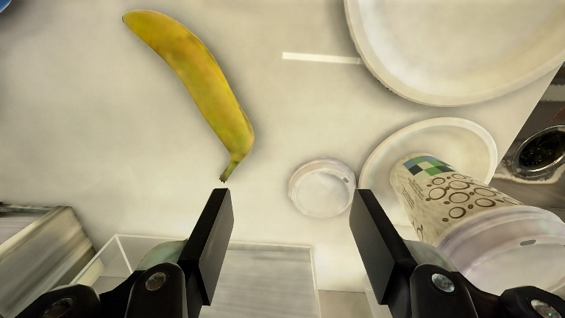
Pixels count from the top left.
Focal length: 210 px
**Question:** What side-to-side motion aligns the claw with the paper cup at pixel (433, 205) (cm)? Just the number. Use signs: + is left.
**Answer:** -12

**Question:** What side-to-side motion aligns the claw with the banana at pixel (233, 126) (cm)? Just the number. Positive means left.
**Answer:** 5

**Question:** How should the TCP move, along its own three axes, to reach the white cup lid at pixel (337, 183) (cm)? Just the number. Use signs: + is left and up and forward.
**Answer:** [-6, -8, 13]

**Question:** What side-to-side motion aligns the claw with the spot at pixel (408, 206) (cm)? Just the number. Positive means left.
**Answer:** -12

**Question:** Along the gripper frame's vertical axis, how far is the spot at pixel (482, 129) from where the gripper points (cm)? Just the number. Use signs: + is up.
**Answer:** -1

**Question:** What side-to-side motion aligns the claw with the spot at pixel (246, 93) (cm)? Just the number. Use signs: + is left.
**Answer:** 4

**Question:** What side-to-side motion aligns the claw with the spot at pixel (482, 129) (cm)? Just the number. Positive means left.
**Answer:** -20

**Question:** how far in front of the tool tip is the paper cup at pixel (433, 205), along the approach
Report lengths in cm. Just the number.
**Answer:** 6

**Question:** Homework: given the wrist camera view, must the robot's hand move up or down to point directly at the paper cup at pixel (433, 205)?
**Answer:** down

